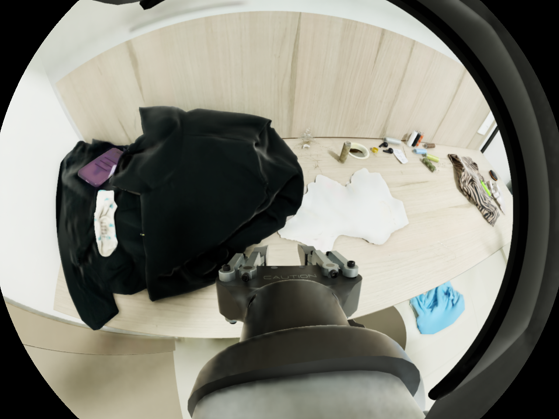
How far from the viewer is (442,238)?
0.362 meters

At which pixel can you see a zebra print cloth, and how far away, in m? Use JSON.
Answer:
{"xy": [489, 212], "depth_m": 0.384}

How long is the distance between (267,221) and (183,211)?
0.461 feet

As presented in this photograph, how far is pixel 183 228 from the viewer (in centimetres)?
28.9

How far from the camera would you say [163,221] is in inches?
11.14

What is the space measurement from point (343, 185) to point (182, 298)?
0.400 metres

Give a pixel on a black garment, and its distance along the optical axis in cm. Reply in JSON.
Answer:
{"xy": [216, 169], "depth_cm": 30.1}

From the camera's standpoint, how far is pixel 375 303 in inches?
11.51

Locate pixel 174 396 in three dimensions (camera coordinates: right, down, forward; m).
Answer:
(-0.522, 0.934, 0.580)

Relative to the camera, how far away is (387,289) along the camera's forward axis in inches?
12.00

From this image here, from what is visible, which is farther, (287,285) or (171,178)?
(171,178)

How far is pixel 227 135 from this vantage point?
328 millimetres

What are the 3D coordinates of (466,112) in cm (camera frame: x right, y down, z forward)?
(69.8, -36.3, 44.7)

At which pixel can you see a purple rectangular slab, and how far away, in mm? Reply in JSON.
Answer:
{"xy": [107, 168], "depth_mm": 343}

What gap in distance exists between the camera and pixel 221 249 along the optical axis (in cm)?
30.3

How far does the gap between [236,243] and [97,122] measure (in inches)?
20.12

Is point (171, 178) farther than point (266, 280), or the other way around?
point (171, 178)

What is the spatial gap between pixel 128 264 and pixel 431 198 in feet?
2.343

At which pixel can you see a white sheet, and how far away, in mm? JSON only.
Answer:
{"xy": [332, 200], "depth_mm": 404}

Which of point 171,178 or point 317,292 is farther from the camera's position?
point 171,178

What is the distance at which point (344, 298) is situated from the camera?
100mm
